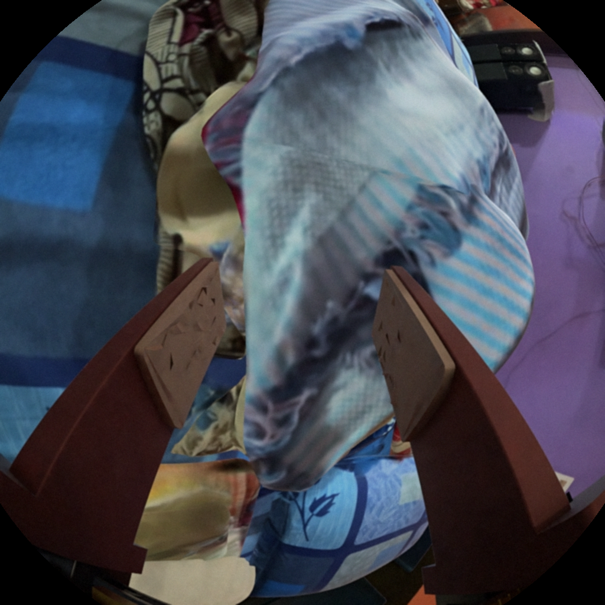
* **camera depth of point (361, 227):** 102 mm
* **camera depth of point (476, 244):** 93 mm
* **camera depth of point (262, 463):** 92 mm
